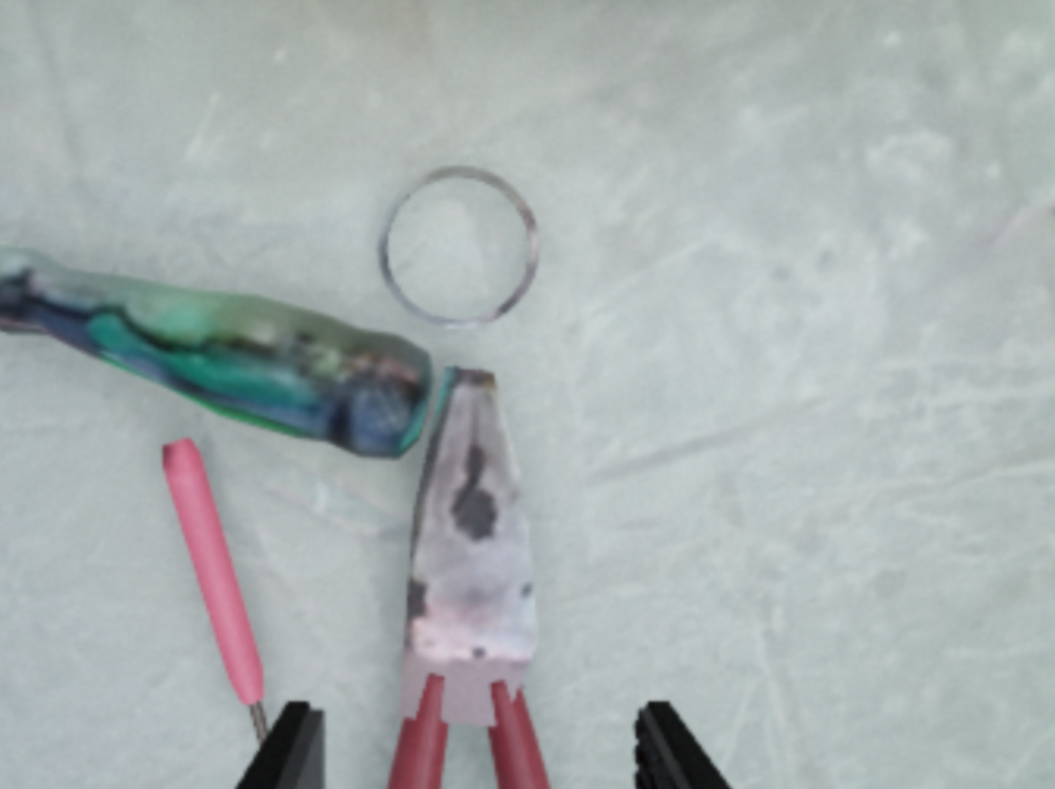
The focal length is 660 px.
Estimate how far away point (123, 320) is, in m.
0.16
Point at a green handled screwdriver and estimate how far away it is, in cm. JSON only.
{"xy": [286, 367], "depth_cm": 15.2}
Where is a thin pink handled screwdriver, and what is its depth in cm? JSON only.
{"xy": [201, 502], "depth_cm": 17.4}
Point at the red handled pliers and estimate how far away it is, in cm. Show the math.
Position in the image: (461, 558)
Endpoints: (468, 366), (468, 722)
Size in pixels = 722 - 366 = 356 px
Physical size ≈ 9.1 cm
Distance from the camera = focal length × physical size / size in pixels = 660 × 9.1 / 356 = 16.9 cm
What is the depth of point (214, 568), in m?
0.17
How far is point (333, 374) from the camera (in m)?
0.15
